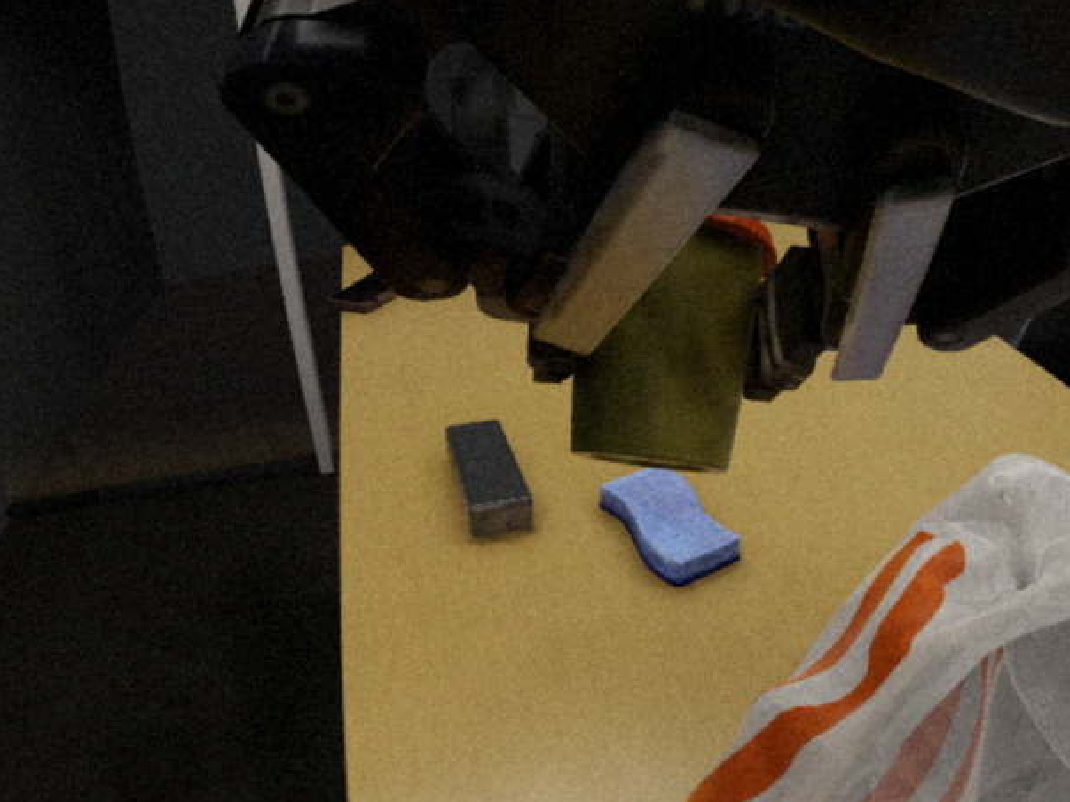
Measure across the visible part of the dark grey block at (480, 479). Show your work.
Physical size ≈ 5.2 cm
Opposite edges: (457, 486), (519, 468)
Size in pixels = √((519 − 457)² + (486 − 468)²) = 65 px
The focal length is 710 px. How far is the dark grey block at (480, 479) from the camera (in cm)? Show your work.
Distance = focal length × physical size / size in pixels = 710 × 5.2 / 65 = 56.8 cm
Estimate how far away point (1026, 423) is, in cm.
61.8
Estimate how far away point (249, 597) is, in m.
2.00
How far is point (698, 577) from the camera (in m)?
0.49
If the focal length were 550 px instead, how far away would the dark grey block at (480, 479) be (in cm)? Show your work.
Distance = focal length × physical size / size in pixels = 550 × 5.2 / 65 = 44.0 cm
